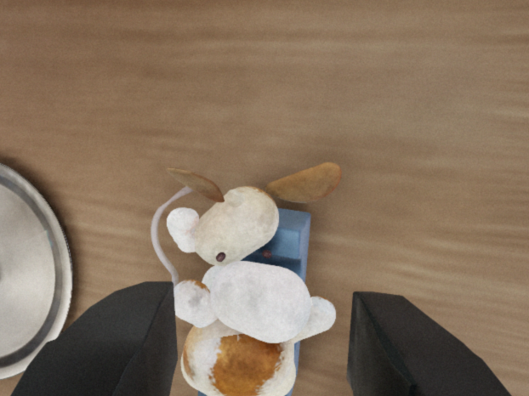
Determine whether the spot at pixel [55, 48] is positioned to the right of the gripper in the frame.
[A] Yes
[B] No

[B]

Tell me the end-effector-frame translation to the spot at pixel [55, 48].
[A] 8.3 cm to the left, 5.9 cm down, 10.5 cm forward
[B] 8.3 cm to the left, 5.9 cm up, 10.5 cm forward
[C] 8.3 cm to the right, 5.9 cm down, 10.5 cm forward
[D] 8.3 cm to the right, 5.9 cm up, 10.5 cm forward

[B]

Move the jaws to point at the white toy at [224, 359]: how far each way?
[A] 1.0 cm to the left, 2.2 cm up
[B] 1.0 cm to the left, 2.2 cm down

[B]

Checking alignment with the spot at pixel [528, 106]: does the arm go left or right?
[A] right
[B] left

[A]

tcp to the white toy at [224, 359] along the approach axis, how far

1.7 cm

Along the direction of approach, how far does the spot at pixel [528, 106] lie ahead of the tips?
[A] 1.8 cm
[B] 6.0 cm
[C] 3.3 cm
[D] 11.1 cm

[B]

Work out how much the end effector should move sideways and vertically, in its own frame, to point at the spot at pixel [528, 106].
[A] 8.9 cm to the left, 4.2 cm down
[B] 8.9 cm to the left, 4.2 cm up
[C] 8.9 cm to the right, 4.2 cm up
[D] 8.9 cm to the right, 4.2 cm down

[C]

